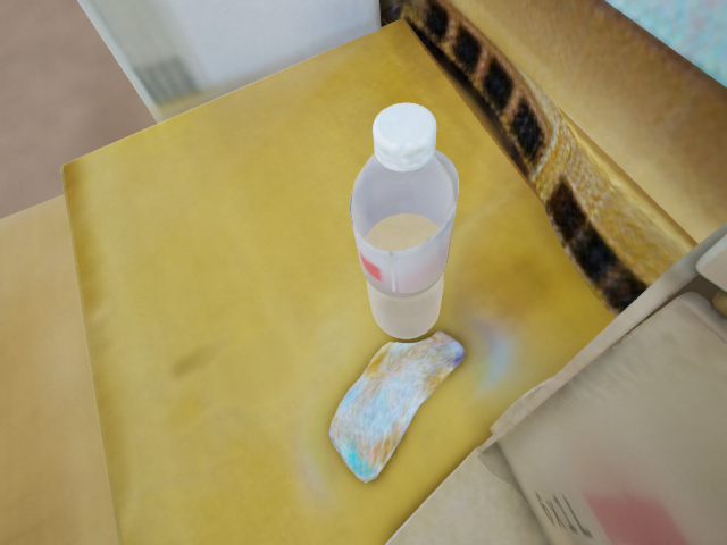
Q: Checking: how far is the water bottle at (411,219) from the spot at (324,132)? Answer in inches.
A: 13.4 inches
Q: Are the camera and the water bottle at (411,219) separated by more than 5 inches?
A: yes
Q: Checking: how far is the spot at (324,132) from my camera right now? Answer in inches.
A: 20.7 inches
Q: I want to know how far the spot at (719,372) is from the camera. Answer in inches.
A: 3.3 inches
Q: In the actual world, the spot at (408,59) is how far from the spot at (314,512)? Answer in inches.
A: 21.4 inches
